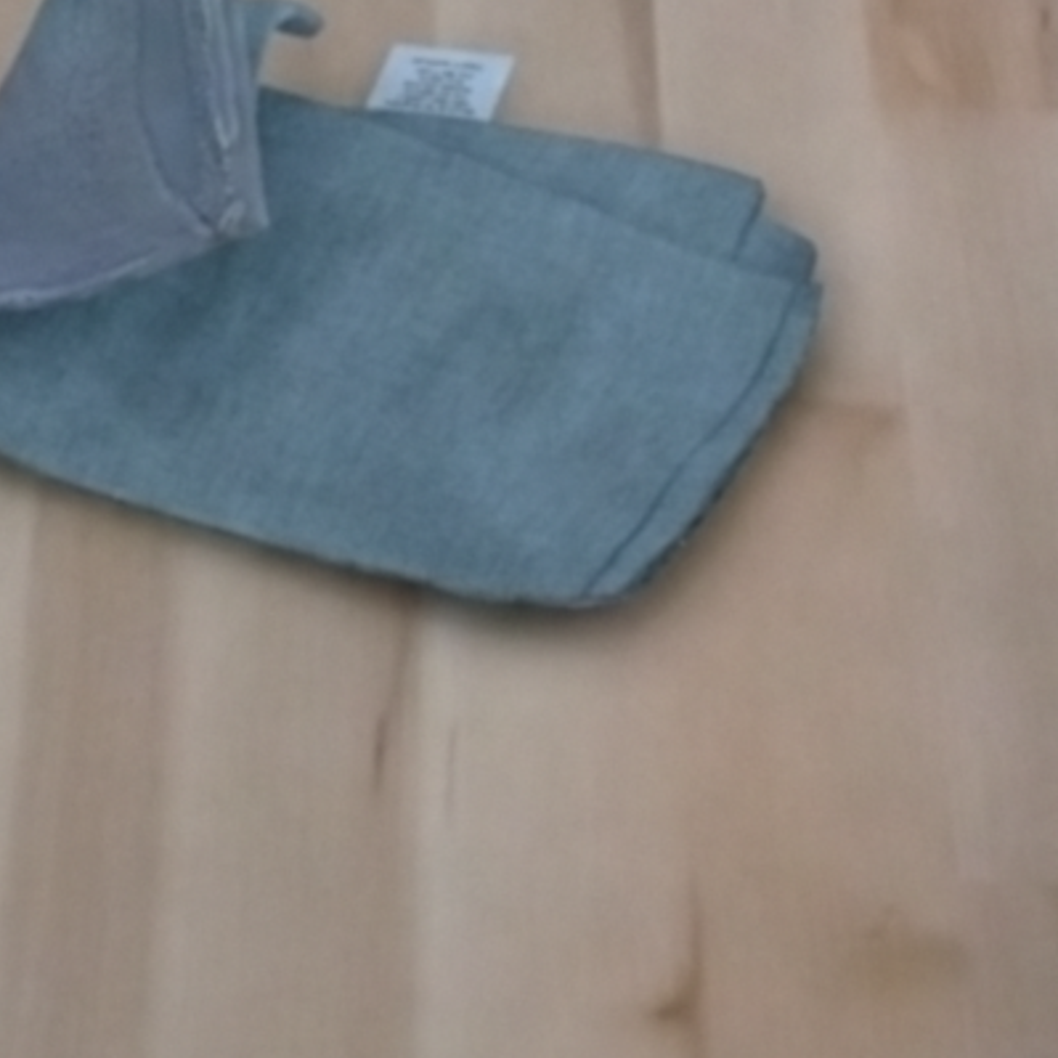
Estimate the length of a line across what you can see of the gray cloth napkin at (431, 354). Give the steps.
Physical size ≈ 16.1 cm
Opposite edges: (11, 67), (692, 533)
Size in pixels = √((692 − 11)² + (533 − 67)²) = 825 px
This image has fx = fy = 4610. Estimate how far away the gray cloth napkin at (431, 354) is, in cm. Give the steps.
Distance from the camera = focal length × physical size / size in pixels = 4610 × 16.1 / 825 = 90.0 cm
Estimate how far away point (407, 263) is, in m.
0.893
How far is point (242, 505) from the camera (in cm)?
83.9
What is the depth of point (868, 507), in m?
0.846
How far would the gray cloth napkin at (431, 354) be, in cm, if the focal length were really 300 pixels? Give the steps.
Distance from the camera = focal length × physical size / size in pixels = 300 × 16.1 / 825 = 5.9 cm
